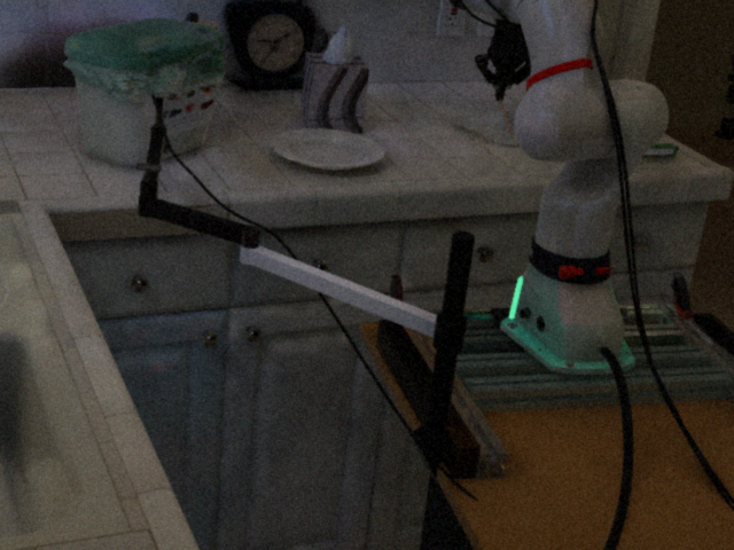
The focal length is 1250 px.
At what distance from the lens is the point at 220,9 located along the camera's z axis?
2595 mm

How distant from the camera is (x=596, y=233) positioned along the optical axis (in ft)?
5.985

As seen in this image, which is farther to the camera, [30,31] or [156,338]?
[30,31]

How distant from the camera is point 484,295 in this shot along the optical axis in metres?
2.404

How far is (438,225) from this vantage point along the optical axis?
90.31 inches

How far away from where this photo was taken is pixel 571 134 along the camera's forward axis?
172.1 centimetres

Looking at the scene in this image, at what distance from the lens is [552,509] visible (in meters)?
1.558

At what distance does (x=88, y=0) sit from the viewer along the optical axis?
248.3cm

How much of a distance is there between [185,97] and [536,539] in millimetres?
1066

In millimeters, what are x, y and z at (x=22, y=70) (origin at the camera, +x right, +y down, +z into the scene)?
(-686, -408, 2491)

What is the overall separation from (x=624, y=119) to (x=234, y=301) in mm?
783

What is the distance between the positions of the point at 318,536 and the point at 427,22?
3.771 ft

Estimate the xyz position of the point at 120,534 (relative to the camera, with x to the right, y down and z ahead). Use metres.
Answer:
(-0.245, 0.259, 1.248)

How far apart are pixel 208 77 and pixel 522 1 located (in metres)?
0.642

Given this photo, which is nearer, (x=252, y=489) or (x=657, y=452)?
(x=657, y=452)

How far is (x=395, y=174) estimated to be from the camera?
227.6 centimetres

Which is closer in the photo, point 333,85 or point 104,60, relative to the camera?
point 104,60
